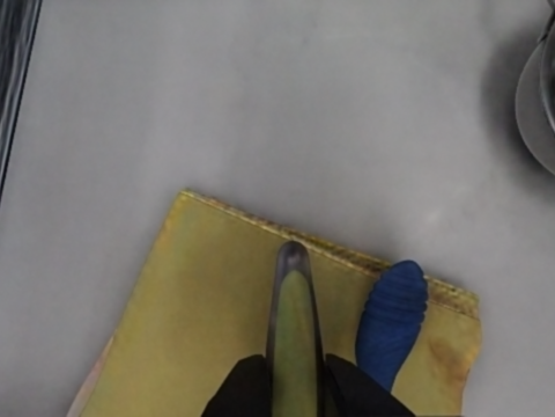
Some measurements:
> Distance of the blue-handled spoon at (396, 287) from the lens? In cm, please. Format: JSON
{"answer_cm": 9.5}
> Work out how far the point at (72, 96) is from the blue-handled spoon at (396, 287). In cm, please. Format: JSON
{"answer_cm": 17.4}
> Let me check the distance from the point at (438, 247) to the point at (190, 107). In cm, please. Format: JSON
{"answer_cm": 14.3}
> depth from camera for the point at (190, 107)
In cm, please. Format: JSON
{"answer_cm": 12.2}
> Estimate the distance between the camera and the point at (380, 12). In cm, please. Format: JSON
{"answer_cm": 13.2}
> I'd like the distance from the camera to the point at (438, 247). In cm, please. Format: JSON
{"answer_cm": 12.7}
> Looking at this photo, what's the depth of the point at (109, 109)? In cm, please. Format: JSON
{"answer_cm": 11.9}
> I want to know how far the point at (72, 96) is from the camera. In cm, please. Format: JSON
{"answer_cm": 11.8}
